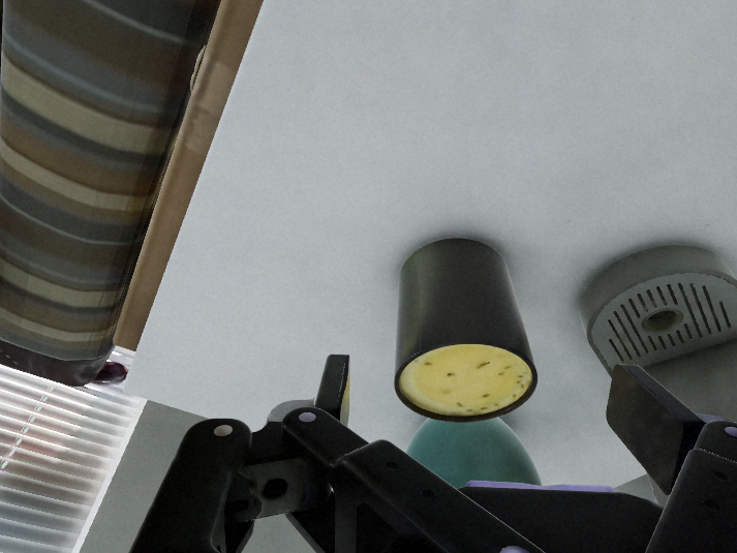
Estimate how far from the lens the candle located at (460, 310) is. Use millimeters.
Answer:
Around 288 mm
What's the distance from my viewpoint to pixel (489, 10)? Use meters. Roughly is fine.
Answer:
Around 0.25 m
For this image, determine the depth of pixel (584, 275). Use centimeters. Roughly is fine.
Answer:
Around 37 cm
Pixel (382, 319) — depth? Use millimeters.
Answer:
Around 413 mm
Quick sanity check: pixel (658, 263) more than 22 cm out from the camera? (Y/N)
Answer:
Y
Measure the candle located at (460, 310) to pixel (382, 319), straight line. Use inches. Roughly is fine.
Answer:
Around 5 in
